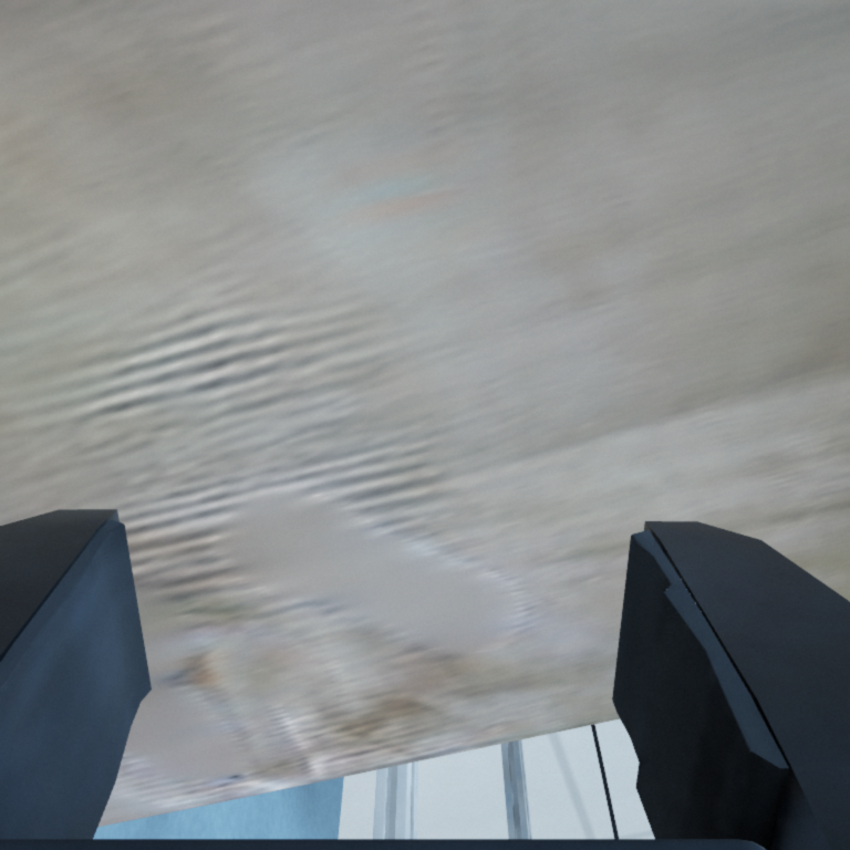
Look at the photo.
sideways move to the spot at pixel <632, 231>:
Right by 5.1cm
jaw tip to the spot at pixel <64, 343> distance:
14.6cm
lateral correction for the spot at pixel <41, 53>:
Left
depth at the spot at pixel <41, 53>:
17.7cm
Image vertical correction to aim the fingers at the spot at pixel <632, 231>:
Up
depth at the spot at pixel <632, 231>:
19.6cm
